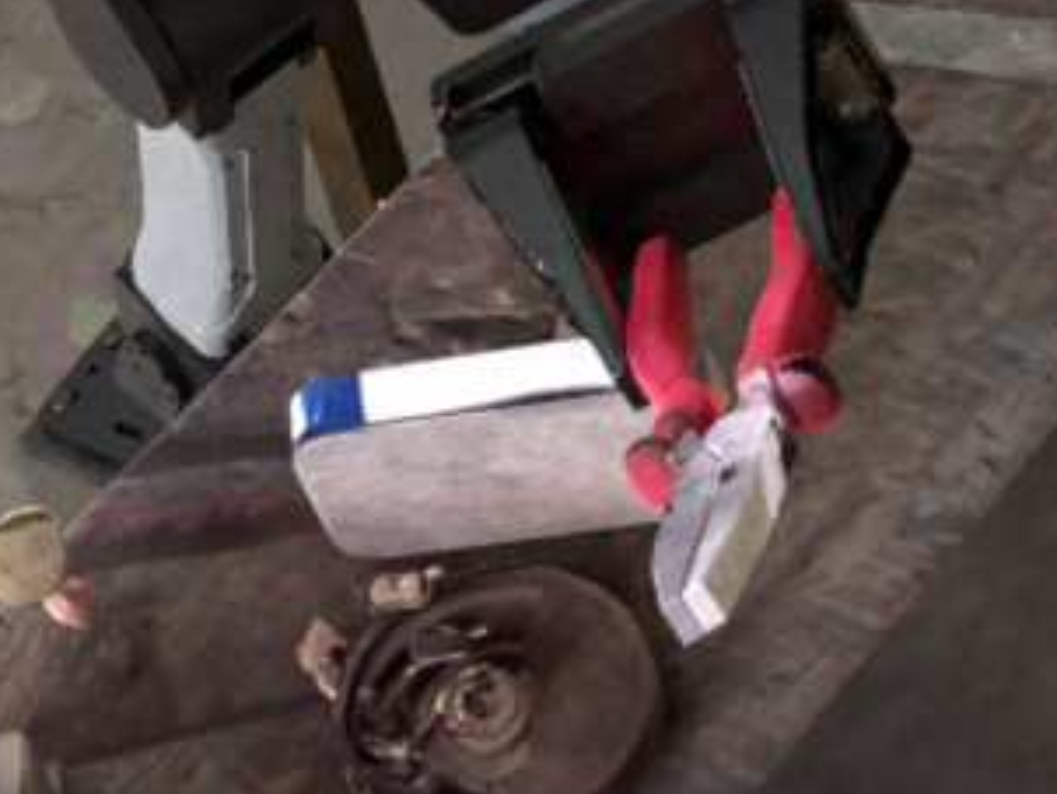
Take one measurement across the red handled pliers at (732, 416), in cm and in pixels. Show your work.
True size: about 3.8 cm
Endpoints: (658, 414), (835, 419)
Apparent size = sqrt((835 - 658)^2 + (419 - 414)^2) = 177 px
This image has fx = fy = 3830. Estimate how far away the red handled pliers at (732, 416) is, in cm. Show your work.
Depth = focal length * true size / apparent size = 3830 * 3.8 / 177 = 82.2 cm
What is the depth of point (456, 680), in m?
1.091
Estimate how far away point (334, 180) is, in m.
2.193
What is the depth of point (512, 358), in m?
1.090
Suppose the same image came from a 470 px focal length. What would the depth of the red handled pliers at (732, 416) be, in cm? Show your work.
Depth = focal length * true size / apparent size = 470 * 3.8 / 177 = 10.1 cm
